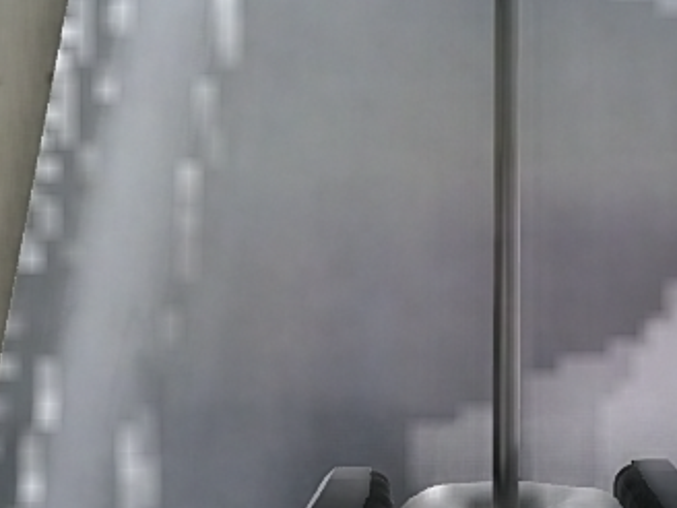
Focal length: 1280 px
Tell me by how much the spot at 120,124 is farther from the camera than the metal skewer at pixel 502,155. Reply in plain English.
Behind the metal skewer at pixel 502,155, at a greater camera distance, sits the spot at 120,124, by 3.7 cm.
The spot at 438,42 is how far from the camera? Reply in plain English.
The photo places the spot at 438,42 at a depth of 15.5 cm.
Find the depth of the spot at 325,1. Reply in plain English.
Along the camera's viewing axis, the spot at 325,1 is 15.7 cm out.
